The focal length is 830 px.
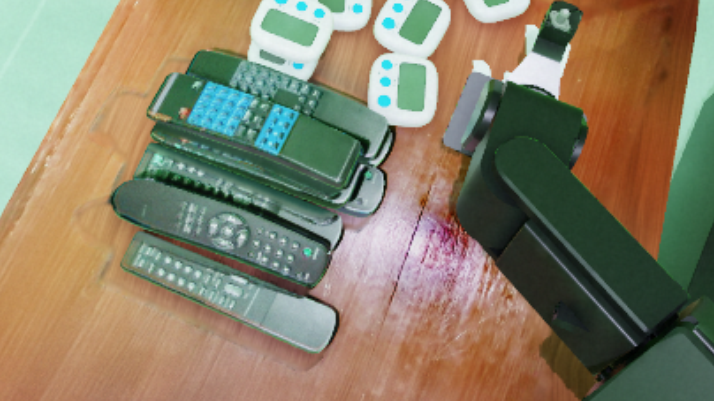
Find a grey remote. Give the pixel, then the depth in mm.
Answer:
[288,325], 706 mm

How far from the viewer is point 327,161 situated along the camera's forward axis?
2.354 feet

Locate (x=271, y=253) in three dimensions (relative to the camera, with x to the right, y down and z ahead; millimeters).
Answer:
(-74, 46, 709)

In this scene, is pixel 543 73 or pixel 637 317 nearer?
pixel 637 317

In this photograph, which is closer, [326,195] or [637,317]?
[637,317]

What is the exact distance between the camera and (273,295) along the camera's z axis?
714mm

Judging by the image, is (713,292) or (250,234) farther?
(713,292)

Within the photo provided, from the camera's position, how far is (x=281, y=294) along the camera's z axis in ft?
2.35

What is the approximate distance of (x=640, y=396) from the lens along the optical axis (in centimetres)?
47.7

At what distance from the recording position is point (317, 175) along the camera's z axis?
71.7 centimetres

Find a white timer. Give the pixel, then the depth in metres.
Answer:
(407, 16), 0.837 metres

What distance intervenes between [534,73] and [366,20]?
0.22m

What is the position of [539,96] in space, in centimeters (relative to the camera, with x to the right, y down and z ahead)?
(12.8, -7.3, 58.6)

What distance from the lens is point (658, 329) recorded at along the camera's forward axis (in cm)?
50.6

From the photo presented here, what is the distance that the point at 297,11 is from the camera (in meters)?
0.80

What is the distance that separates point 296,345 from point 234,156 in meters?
0.18

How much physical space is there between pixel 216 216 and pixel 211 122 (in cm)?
8.4

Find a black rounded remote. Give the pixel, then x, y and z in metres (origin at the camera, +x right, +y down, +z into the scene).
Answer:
[243, 239], at (-0.099, 0.034, 0.708)

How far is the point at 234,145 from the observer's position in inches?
28.76

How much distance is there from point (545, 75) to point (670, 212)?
0.48 meters
